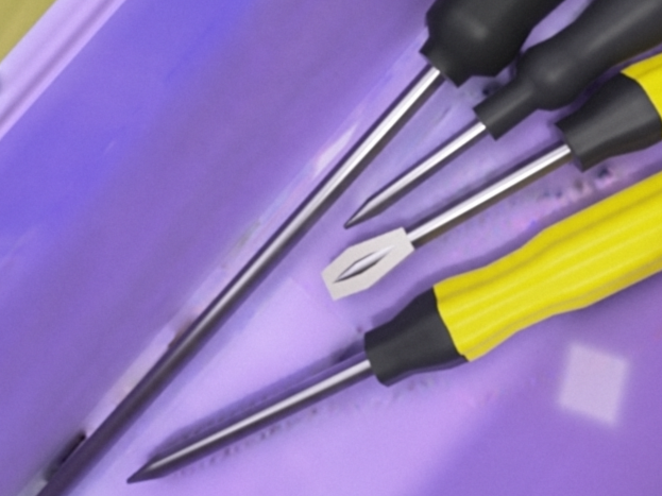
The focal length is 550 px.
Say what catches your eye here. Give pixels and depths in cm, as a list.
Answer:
- yellow screwdriver [522, 278]: 10.1 cm

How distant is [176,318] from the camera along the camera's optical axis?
13.8 cm

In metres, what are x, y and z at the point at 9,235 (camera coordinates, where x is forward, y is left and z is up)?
(0.086, 0.043, 0.003)

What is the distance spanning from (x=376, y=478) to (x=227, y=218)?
0.063 m

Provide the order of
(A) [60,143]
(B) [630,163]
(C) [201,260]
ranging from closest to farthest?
(A) [60,143] < (B) [630,163] < (C) [201,260]

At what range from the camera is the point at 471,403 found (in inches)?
4.68

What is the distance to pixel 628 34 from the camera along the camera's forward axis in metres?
0.093

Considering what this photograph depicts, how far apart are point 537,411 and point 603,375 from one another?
0.015 metres

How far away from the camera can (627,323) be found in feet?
0.354

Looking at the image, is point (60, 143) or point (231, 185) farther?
point (231, 185)

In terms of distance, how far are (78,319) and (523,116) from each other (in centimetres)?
9.2

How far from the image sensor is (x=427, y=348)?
107 millimetres

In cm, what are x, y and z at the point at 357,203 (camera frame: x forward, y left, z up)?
(12.6, -0.7, 1.1)

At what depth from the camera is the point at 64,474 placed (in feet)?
0.462

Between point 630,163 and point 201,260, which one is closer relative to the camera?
point 630,163

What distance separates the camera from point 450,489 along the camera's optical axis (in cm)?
12.1

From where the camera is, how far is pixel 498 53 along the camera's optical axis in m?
0.100

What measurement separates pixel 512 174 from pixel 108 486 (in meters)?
0.113
